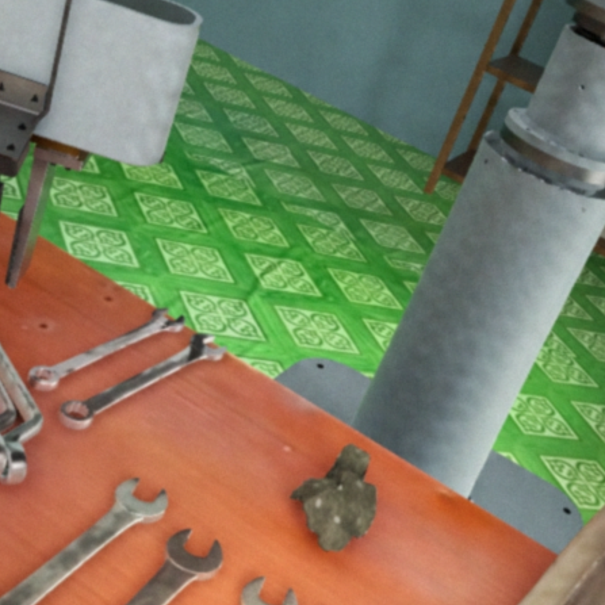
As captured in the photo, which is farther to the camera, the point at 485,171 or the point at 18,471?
the point at 485,171

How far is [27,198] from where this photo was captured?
54.1cm

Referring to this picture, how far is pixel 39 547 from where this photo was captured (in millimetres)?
458

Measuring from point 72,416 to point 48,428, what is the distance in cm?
1.9

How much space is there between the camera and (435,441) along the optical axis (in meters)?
1.095

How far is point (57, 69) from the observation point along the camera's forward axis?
490 mm

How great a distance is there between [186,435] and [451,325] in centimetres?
53.2

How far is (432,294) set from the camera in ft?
3.462

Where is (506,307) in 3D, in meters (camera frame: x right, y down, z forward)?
(0.223, 0.006, 1.009)

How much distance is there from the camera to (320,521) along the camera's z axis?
511 millimetres

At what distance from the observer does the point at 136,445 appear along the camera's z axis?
0.542m

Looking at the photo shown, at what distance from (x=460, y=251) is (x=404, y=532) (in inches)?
20.33

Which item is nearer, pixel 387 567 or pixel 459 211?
pixel 387 567

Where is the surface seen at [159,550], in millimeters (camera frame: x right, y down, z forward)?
(-73, 127, 480)

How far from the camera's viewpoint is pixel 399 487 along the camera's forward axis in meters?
0.588

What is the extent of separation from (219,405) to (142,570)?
15.3 cm

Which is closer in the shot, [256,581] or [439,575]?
[256,581]
